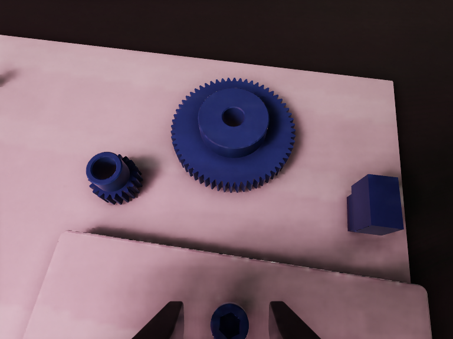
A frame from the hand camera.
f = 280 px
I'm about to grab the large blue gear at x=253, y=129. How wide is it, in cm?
6.1
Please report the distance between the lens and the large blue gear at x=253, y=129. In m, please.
0.127
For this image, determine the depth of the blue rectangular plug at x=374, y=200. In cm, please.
10.8
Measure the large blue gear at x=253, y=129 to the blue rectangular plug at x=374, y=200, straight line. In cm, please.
5.8
